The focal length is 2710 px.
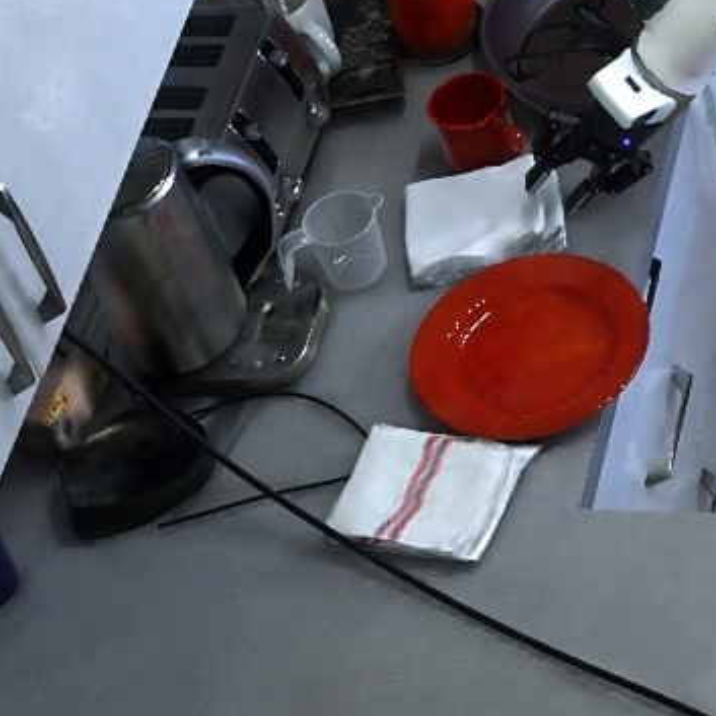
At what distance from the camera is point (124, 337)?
2930 millimetres

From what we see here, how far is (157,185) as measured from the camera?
9.211 feet

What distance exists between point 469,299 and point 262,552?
36.8 cm

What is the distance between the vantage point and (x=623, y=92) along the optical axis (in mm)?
2796

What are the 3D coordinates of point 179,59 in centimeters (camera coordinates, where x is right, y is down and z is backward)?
(-20.3, -34.0, -308.9)

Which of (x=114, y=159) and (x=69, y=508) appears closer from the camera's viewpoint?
(x=114, y=159)

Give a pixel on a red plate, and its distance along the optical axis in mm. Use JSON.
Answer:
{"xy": [524, 351], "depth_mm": 2865}

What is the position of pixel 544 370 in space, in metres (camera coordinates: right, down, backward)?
(0.196, 0.013, -2.840)

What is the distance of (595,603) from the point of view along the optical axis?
2.624m

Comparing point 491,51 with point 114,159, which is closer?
point 114,159

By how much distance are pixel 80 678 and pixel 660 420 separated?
2.558 ft

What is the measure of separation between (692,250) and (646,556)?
701 millimetres

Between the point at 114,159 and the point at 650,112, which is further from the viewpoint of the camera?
the point at 650,112

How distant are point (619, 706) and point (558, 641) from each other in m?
0.102

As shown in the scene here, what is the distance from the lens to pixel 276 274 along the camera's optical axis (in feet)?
9.881

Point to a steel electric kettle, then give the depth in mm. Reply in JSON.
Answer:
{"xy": [155, 325], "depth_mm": 2893}

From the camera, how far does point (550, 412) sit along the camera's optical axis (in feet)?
9.133

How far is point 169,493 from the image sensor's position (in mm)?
2840

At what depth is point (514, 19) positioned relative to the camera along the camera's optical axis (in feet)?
10.498
